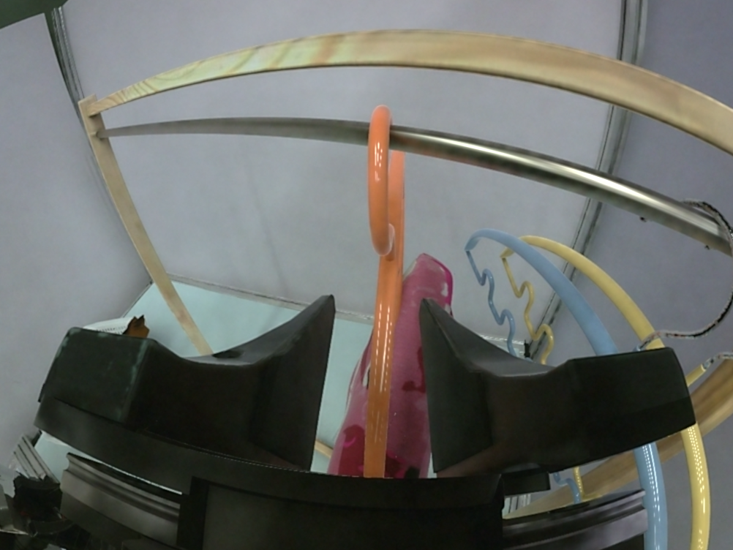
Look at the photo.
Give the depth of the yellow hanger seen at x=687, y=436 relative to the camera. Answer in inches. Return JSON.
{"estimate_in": 3.2}
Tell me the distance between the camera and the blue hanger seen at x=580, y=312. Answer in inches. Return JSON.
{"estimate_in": 5.4}
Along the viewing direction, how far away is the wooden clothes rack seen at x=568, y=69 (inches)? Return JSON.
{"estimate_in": 2.5}
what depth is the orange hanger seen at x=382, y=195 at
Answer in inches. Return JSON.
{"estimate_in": 4.0}
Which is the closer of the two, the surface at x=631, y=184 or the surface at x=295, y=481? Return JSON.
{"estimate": "surface at x=295, y=481"}
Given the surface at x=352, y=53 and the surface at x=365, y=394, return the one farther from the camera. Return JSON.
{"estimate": "surface at x=365, y=394"}
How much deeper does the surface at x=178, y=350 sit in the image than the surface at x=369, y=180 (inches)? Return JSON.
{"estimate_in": 24.6}
